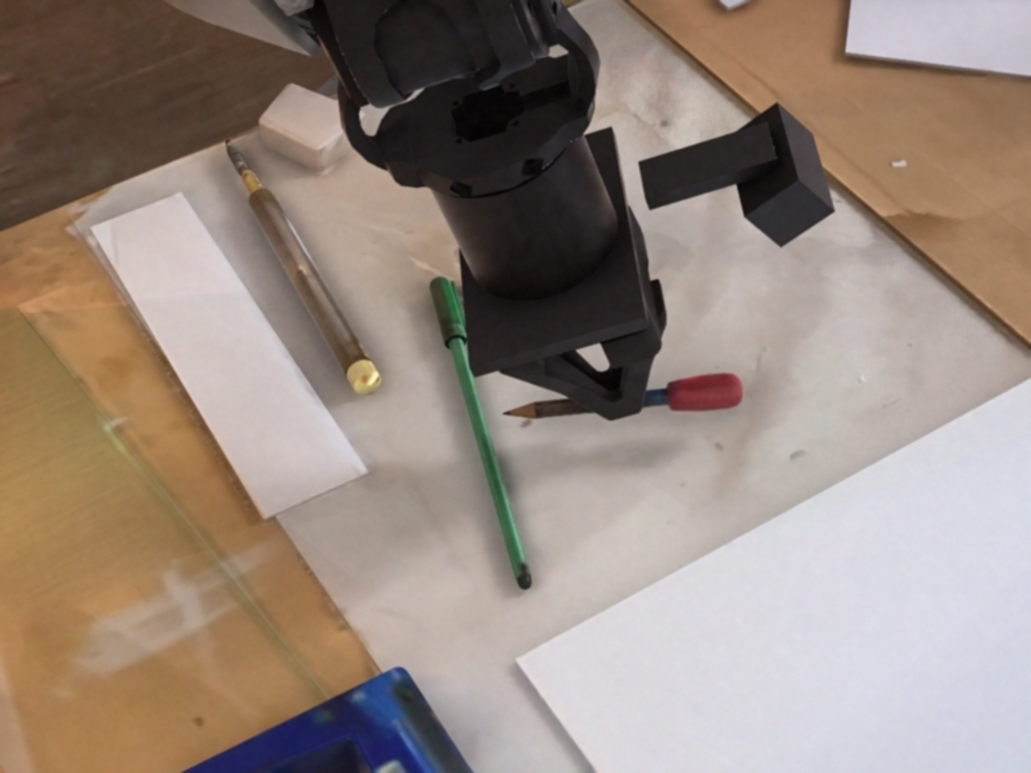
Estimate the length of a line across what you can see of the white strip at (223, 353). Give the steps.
Actual span ≈ 4.7 cm
Endpoints: (180, 380), (270, 326)
Apparent span = √((270 - 180)² + (380 - 326)²) = 105 px
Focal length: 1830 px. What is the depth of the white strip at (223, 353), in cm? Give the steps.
Depth = focal length · actual span / apparent span = 1830 · 4.7 / 105 = 81.9 cm
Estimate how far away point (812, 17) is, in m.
0.939
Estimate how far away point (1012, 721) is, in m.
0.660
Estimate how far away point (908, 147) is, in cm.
87.0
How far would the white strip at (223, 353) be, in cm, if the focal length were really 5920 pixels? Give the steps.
Depth = focal length · actual span / apparent span = 5920 · 4.7 / 105 = 265.0 cm
